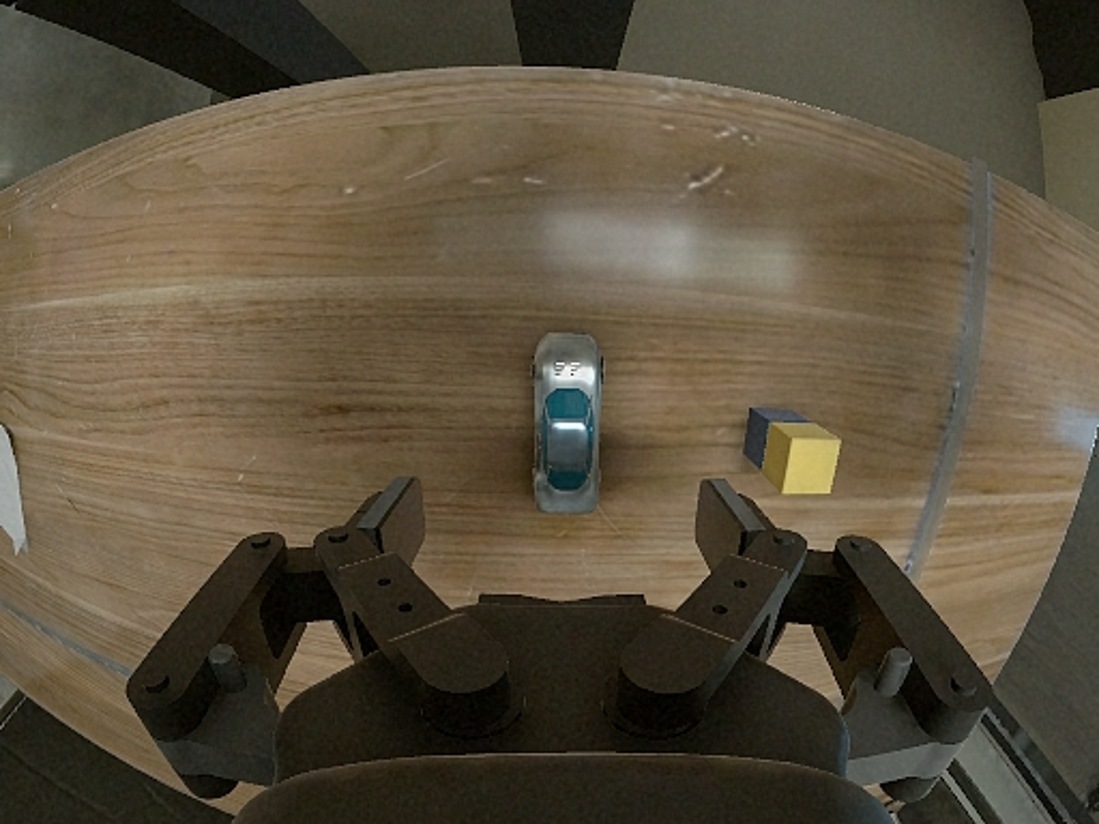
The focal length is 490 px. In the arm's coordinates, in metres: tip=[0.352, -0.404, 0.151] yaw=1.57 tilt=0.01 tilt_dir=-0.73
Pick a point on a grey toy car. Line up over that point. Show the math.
Grey toy car: pixel (567, 368)
Spot straight below the gripper: (560, 433)
Offset right in the image ≈ 0.003 m
Offset up in the image ≈ 0.028 m
Image right, in the arm's axes = (cos(yaw), sin(yaw)) = (cos(1.57), sin(1.57)) = (0.001, 1.000)
Image up, in the arm's axes = (-sin(yaw), cos(yaw)) = (-1.000, 0.001)
Move = offset right × image right + offset up × image up = 0.003 × (0.001, 1.000) + 0.028 × (-1.000, 0.001) = (-0.028, 0.003) m
New position = tip + move = (0.352, -0.404) + (-0.028, 0.003) = (0.324, -0.401) m
Distance to move = √((-0.028)² + 0.003²) = 0.028 m
Lined up before moving (within 0.02 m)? 0.028 ≥ 0.02, so no
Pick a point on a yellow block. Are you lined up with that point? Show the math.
Yellow block: pixel (797, 447)
Spot straight below the gripper: (560, 433)
Offset right in the image ≈ 0.100 m
Offset up in the image ≈ 0.004 m
Image right, in the arm's axes = (cos(yaw), sin(yaw)) = (cos(1.57), sin(1.57)) = (0.001, 1.000)
Image up, in the arm's axes = (-sin(yaw), cos(yaw)) = (-1.000, 0.001)
Move = offset right × image right + offset up × image up = 0.100 × (0.001, 1.000) + 0.004 × (-1.000, 0.001) = (-0.004, 0.100) m
New position = tip + move = (0.352, -0.404) + (-0.004, 0.100) = (0.348, -0.304) m
Distance to move = √((-0.004)² + 0.100²) = 0.100 m
Lined up (within 0.02 m)? 0.100 ≥ 0.02, so no
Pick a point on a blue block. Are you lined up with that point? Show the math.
Blue block: pixel (756, 445)
Spot straight below the gripper: (560, 433)
Offset right in the image ≈ 0.096 m
Offset up in the image ≈ -0.007 m
Image right, in the arm's axes = (cos(yaw), sin(yaw)) = (cos(1.57), sin(1.57)) = (0.001, 1.000)
Image up, in the arm's axes = (-sin(yaw), cos(yaw)) = (-1.000, 0.001)
Move = offset right × image right + offset up × image up = 0.096 × (0.001, 1.000) + (-0.007) × (-1.000, 0.001) = (0.007, 0.096) m
New position = tip + move = (0.352, -0.404) + (0.007, 0.096) = (0.359, -0.308) m
Distance to move = √(0.007² + 0.096²) = 0.096 m
Lined up (within 0.02 m)? 0.096 ≥ 0.02, so no
